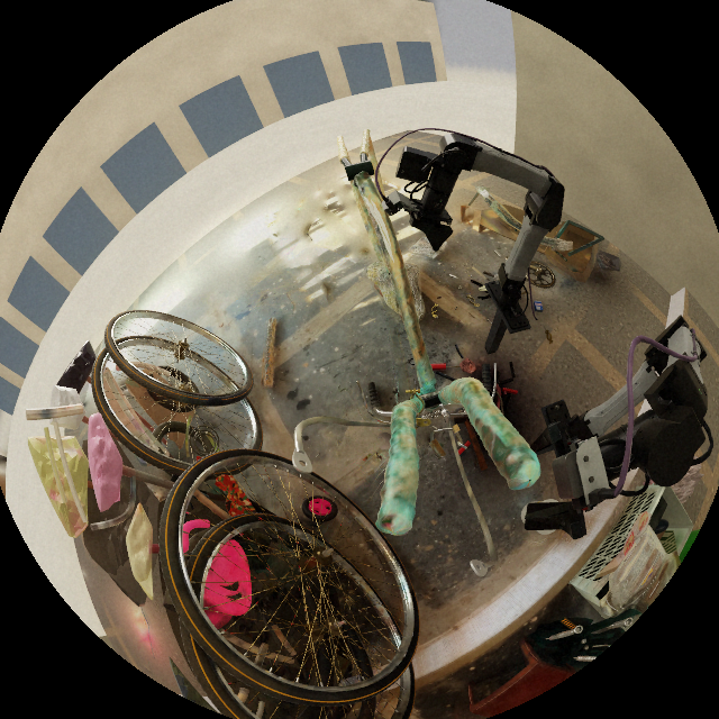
[request] How far off is point (x=196, y=539) from the bicycle wheel located at (x=189, y=482) (inches)?
[reply] They're about 8.8 inches apart.
[request] Any idea how far point (x=419, y=301) is from point (x=363, y=216) (inches)?
[reply] Around 17.4 inches.
[request] So how far away from us is point (x=418, y=170) in this picture (inches)?
[reply] Looks like 16.4 inches.
